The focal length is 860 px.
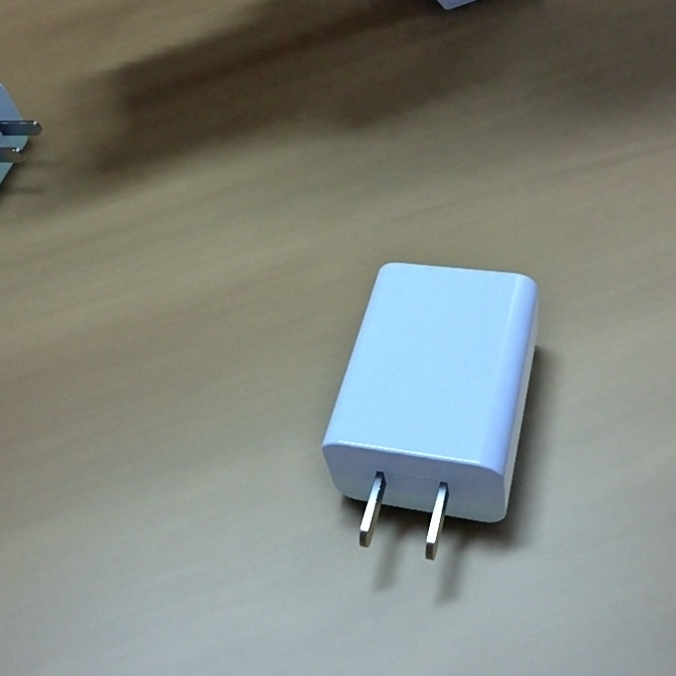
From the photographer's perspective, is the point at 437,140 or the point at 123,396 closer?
the point at 123,396

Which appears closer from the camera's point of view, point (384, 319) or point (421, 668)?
point (421, 668)

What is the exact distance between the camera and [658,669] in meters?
0.152

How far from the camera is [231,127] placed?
272 millimetres

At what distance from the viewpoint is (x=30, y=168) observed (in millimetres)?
277

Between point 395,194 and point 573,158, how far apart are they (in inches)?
1.98

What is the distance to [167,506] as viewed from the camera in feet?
0.623

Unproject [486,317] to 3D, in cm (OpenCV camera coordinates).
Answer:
(3.1, -0.4, 17.7)

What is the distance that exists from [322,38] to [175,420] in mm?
156

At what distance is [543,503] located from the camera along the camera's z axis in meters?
0.175

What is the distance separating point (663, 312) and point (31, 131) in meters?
0.194

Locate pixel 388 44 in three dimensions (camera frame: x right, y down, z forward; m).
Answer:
(0.017, -0.098, 0.286)

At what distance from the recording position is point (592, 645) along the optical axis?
0.514 feet

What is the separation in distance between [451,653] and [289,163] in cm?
15.1

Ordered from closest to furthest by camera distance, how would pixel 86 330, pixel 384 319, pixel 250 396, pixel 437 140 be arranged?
1. pixel 384 319
2. pixel 250 396
3. pixel 86 330
4. pixel 437 140

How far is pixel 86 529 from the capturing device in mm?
190

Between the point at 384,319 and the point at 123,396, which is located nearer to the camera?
the point at 384,319

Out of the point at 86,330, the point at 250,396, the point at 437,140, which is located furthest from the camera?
the point at 437,140

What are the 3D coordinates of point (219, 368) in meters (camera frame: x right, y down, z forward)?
(-0.029, 0.007, 0.212)

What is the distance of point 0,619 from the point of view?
0.180 meters

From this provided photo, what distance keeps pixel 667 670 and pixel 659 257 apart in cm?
10.0

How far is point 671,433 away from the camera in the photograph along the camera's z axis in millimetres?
180
